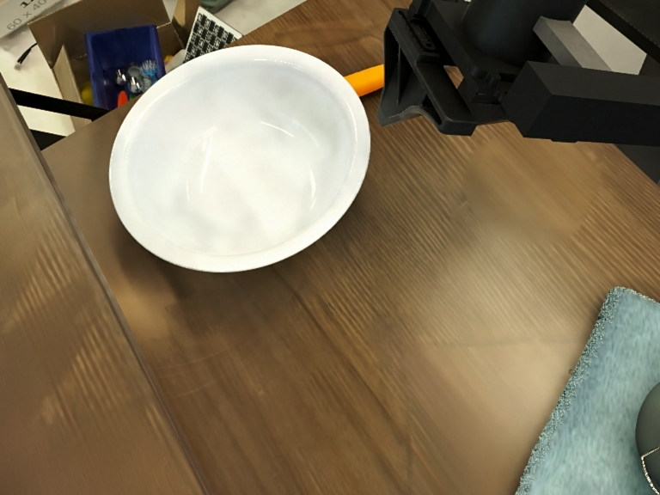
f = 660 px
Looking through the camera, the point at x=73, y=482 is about 36.5 centimetres away.
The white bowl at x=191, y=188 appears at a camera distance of 58.3 centimetres.
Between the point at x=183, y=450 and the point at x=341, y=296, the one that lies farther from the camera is the point at x=341, y=296.
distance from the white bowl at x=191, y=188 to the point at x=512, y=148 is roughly 28.1 centimetres
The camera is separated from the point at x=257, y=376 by 51.1 centimetres.
